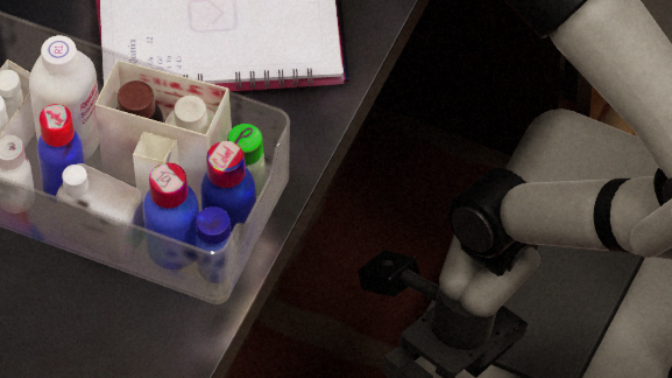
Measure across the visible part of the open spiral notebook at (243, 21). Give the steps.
Actual size ~ 21.1 cm
Endpoints: (99, 32), (342, 15)
Size in pixels = sqrt((342 - 99)**2 + (32 - 15)**2) = 244 px
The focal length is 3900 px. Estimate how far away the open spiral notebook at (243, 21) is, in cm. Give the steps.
Depth = focal length * actual size / size in pixels = 3900 * 21.1 / 244 = 337.3 cm
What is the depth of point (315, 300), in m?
4.29
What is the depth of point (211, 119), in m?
3.24
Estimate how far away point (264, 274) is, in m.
3.25
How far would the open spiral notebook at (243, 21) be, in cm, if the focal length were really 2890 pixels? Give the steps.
Depth = focal length * actual size / size in pixels = 2890 * 21.1 / 244 = 249.9 cm
